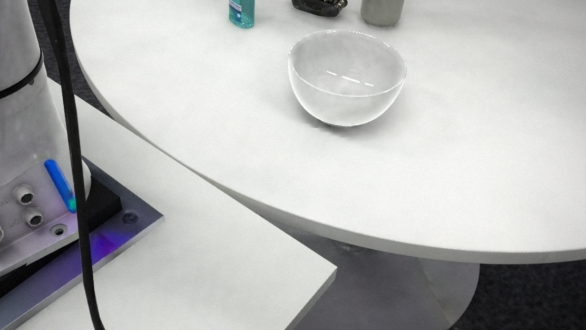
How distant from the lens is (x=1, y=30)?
416 millimetres

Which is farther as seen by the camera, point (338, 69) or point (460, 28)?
point (460, 28)

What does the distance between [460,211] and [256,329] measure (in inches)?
11.04

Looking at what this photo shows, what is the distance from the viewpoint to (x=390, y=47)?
29.34 inches

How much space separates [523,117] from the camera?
2.580ft

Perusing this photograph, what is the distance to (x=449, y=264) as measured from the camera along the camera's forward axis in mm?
1492

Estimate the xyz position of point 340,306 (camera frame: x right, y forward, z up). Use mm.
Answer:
(116, 1375, -348)

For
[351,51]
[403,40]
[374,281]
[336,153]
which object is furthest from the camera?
[374,281]

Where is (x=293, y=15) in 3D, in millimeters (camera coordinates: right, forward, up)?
(0, 940, 255)

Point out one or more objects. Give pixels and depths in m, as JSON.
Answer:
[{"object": "white bowl", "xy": [360, 91], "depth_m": 0.780}, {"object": "turquoise bottle", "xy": [243, 11], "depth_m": 0.875}]

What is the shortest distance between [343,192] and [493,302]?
954 millimetres

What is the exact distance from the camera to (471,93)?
81.9 cm

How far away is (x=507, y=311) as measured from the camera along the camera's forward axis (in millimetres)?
1416

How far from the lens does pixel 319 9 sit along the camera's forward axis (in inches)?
36.75

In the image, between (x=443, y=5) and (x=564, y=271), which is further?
(x=564, y=271)

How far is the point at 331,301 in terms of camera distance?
1383mm

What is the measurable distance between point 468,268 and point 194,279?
3.605ft

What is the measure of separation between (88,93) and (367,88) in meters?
1.397
